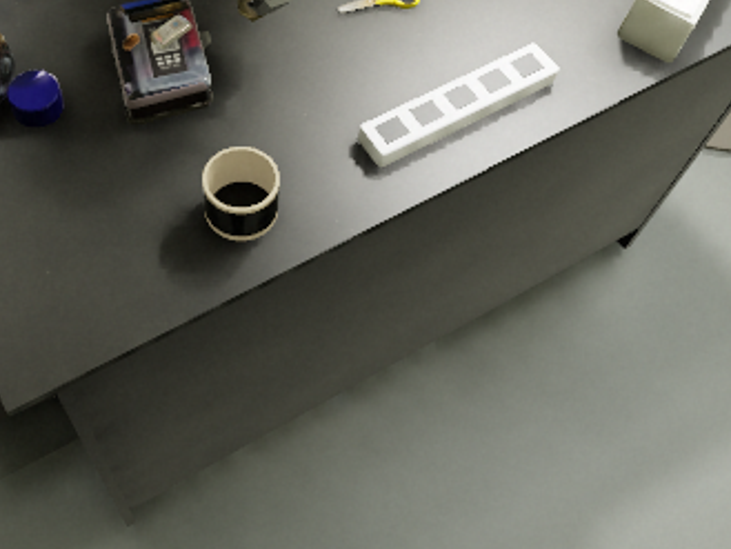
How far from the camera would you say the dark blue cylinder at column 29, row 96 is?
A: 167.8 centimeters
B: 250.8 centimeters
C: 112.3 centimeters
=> C
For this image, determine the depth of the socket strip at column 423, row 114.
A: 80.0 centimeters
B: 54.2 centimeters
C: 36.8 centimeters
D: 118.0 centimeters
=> D
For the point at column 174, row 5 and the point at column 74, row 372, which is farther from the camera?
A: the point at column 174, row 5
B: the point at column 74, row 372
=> A
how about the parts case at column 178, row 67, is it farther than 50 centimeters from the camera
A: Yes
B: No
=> A
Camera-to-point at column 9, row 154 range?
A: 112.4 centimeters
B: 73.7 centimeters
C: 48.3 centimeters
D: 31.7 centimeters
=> A
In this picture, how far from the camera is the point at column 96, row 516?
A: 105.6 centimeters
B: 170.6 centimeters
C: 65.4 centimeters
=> B
